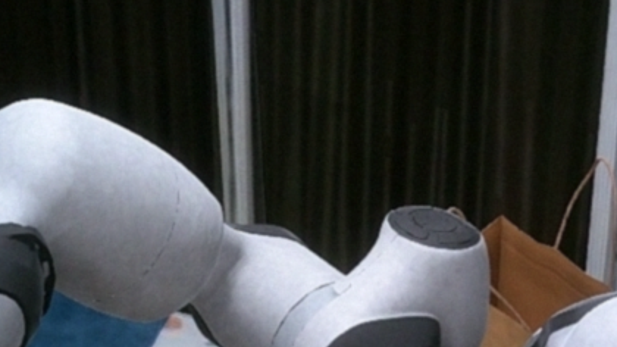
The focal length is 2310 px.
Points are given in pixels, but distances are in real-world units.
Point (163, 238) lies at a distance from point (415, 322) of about 0.27 m.
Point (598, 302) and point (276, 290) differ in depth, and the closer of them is point (598, 302).
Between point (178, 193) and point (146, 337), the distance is 0.95 m.
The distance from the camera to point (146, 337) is 2.38 m.
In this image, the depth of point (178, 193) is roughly 1.44 m.
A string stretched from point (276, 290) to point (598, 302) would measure 0.32 m.
